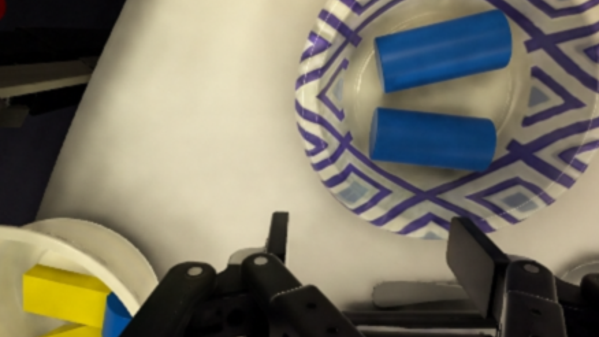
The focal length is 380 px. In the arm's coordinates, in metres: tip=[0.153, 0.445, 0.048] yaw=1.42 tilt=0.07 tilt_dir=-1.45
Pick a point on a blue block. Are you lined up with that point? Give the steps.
Blue block: pixel (476, 54)
Going straight down, the gripper lands at: (358, 194)
Offset right in the picture ~ 0.051 m
Offset up in the picture ~ 0.072 m
Picture right, in the arm's axes = (cos(yaw), sin(yaw)) = (cos(1.42), sin(1.42)) = (0.150, 0.989)
Picture up, in the arm's axes = (-sin(yaw), cos(yaw)) = (-0.989, 0.150)
Move = offset right * picture right + offset up * picture up = 0.051 * (0.150, 0.989) + 0.072 * (-0.989, 0.150) = (-0.064, 0.061) m
New position = tip + move = (0.153, 0.445) + (-0.064, 0.061) = (0.089, 0.506) m
Length of the move = sqrt((-0.064)**2 + 0.061**2) = 0.088 m
Lined up (within 0.02 m)? 0.088 >= 0.02, so no
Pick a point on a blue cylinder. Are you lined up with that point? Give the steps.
Blue cylinder: pixel (421, 147)
Going straight down, the gripper lands at: (358, 194)
Offset right in the picture ~ 0.031 m
Offset up in the picture ~ 0.025 m
Picture right, in the arm's axes = (cos(yaw), sin(yaw)) = (cos(1.42), sin(1.42)) = (0.150, 0.989)
Picture up, in the arm's axes = (-sin(yaw), cos(yaw)) = (-0.989, 0.150)
Move = offset right * picture right + offset up * picture up = 0.031 * (0.150, 0.989) + 0.025 * (-0.989, 0.150) = (-0.020, 0.034) m
New position = tip + move = (0.153, 0.445) + (-0.020, 0.034) = (0.133, 0.479) m
Length of the move = sqrt((-0.020)**2 + 0.034**2) = 0.039 m
Lined up (within 0.02 m)? 0.039 >= 0.02, so no
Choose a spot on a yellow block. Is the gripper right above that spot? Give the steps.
Yellow block: pixel (52, 285)
Going straight down, the gripper lands at: (358, 194)
Offset right in the picture ~ -0.197 m
Offset up in the picture ~ -0.084 m
Picture right, in the arm's axes = (cos(yaw), sin(yaw)) = (cos(1.42), sin(1.42)) = (0.150, 0.989)
Picture up, in the arm's axes = (-sin(yaw), cos(yaw)) = (-0.989, 0.150)
Move = offset right * picture right + offset up * picture up = -0.197 * (0.150, 0.989) + (-0.084) * (-0.989, 0.150) = (0.054, -0.207) m
New position = tip + move = (0.153, 0.445) + (0.054, -0.207) = (0.207, 0.238) m
Length of the move = sqrt(0.054**2 + (-0.207)**2) = 0.214 m
Lined up (within 0.02 m)? 0.214 >= 0.02, so no
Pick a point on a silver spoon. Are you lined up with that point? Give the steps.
Silver spoon: pixel (421, 292)
Going straight down, the gripper lands at: (358, 194)
Offset right in the picture ~ 0.049 m
Offset up in the picture ~ -0.083 m
Picture right, in the arm's axes = (cos(yaw), sin(yaw)) = (cos(1.42), sin(1.42)) = (0.150, 0.989)
Picture up, in the arm's axes = (-sin(yaw), cos(yaw)) = (-0.989, 0.150)
Move = offset right * picture right + offset up * picture up = 0.049 * (0.150, 0.989) + (-0.083) * (-0.989, 0.150) = (0.089, 0.036) m
New position = tip + move = (0.153, 0.445) + (0.089, 0.036) = (0.242, 0.481) m
Length of the move = sqrt(0.089**2 + 0.036**2) = 0.096 m
Lined up (within 0.02 m)? 0.096 >= 0.02, so no
